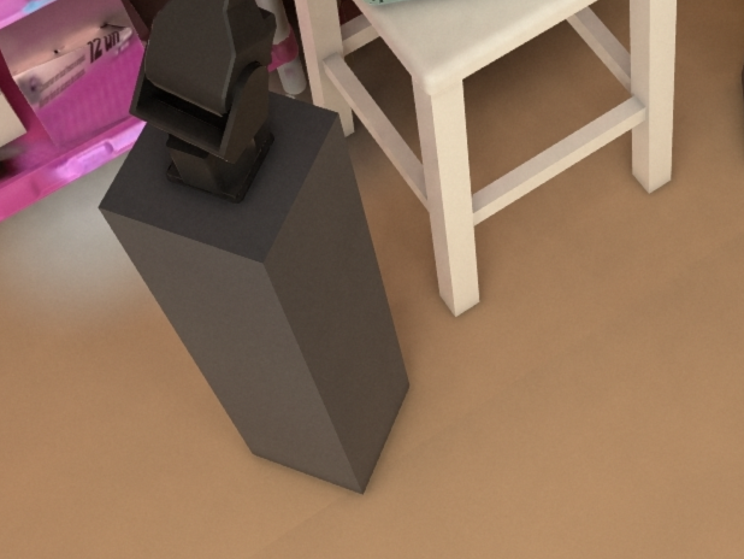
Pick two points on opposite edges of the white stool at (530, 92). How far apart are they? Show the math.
True size ~ 43.8 cm
Endpoints: (309, 82), (672, 99)
Apparent size = sqrt((672 - 309)**2 + (99 - 82)**2) = 363 px
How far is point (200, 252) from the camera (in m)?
1.080
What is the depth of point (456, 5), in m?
1.318
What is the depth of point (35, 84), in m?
1.578
